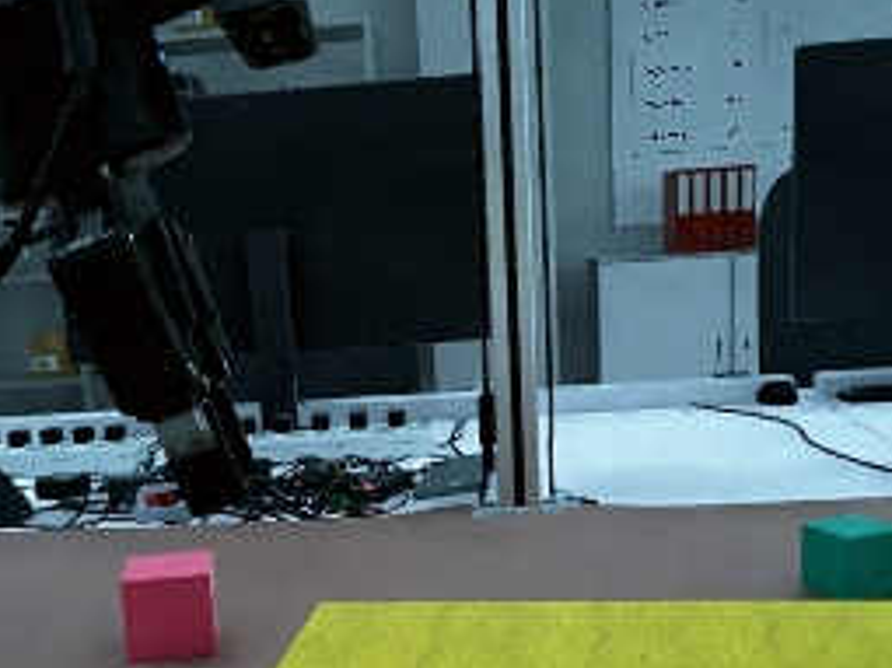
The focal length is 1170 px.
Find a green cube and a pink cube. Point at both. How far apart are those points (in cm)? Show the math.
Green cube: at (834, 557), depth ≈ 84.4 cm
Pink cube: at (166, 582), depth ≈ 81.0 cm
Offset across the image ≈ 47.6 cm
Depth offset = 84.4 - 81.0 = 3.4 cm
Straight-line distance = √(offset across the image² + depth offset²) = √(47.6² + 3.4²) = 47.7 cm
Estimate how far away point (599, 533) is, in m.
1.066
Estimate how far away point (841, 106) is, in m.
1.494
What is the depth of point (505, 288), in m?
1.080
